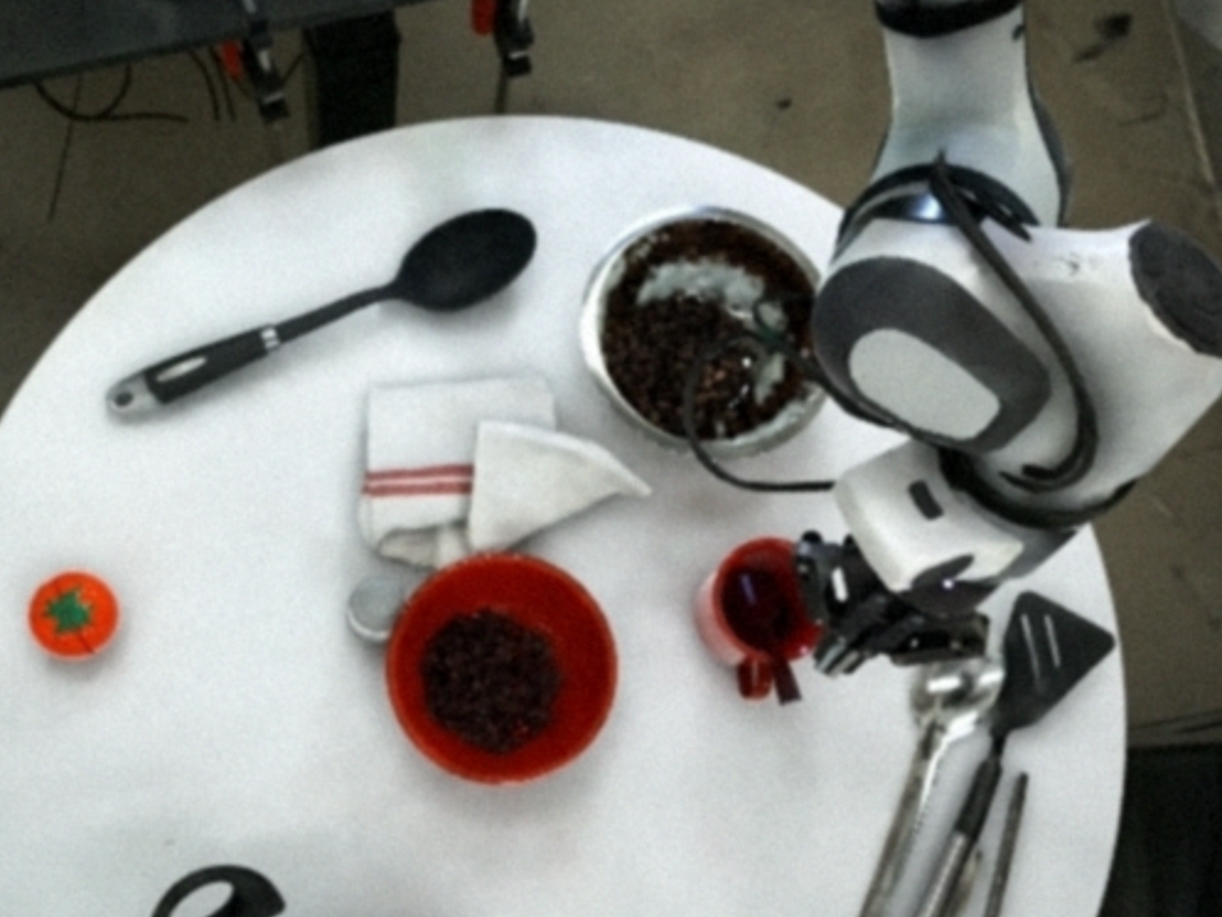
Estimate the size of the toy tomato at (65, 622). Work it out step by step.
True span ≈ 5.8 cm
Opposite edges: (41, 647), (105, 584)
Apparent span = √((105 - 41)² + (647 - 584)²) = 90 px
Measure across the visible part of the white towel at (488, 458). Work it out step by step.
True span ≈ 12.7 cm
Opposite edges: (463, 383), (516, 540)
Apparent span = √((516 - 463)² + (540 - 383)²) = 166 px
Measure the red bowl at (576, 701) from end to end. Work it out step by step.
True span ≈ 16.2 cm
Opposite edges: (501, 553), (501, 784)
Apparent span = 784 - 553 = 231 px
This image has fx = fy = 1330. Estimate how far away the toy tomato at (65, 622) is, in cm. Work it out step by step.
Depth = focal length × true span / apparent span = 1330 × 5.8 / 90 = 85.7 cm
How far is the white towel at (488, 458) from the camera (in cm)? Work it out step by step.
Depth = focal length × true span / apparent span = 1330 × 12.7 / 166 = 101.8 cm
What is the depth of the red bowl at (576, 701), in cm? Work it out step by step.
Depth = focal length × true span / apparent span = 1330 × 16.2 / 231 = 93.3 cm
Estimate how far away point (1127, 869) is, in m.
1.461
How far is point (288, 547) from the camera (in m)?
0.975
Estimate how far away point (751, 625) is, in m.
1.031
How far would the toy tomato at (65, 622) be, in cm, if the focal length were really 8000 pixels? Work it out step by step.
Depth = focal length × true span / apparent span = 8000 × 5.8 / 90 = 515.6 cm
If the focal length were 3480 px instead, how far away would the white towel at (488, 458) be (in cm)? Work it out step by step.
Depth = focal length × true span / apparent span = 3480 × 12.7 / 166 = 266.2 cm
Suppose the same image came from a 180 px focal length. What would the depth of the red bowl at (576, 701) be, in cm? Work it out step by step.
Depth = focal length × true span / apparent span = 180 × 16.2 / 231 = 12.6 cm
